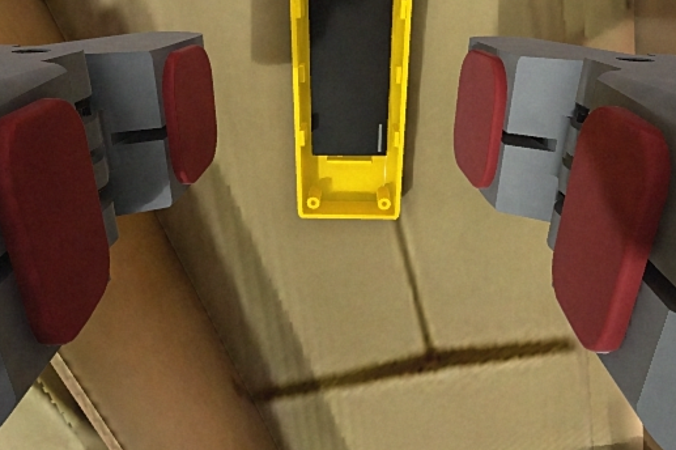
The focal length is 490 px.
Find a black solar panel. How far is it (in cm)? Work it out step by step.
Position in the image: (356, 59)
Endpoints: (308, 12), (391, 12)
Apparent size = 391 - 308 = 83 px
Real size ≈ 2.9 cm
Depth = focal length · real size / apparent size = 490 · 2.9 / 83 = 17.1 cm
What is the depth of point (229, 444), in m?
0.215
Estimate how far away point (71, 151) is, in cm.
6.7
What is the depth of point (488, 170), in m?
0.111
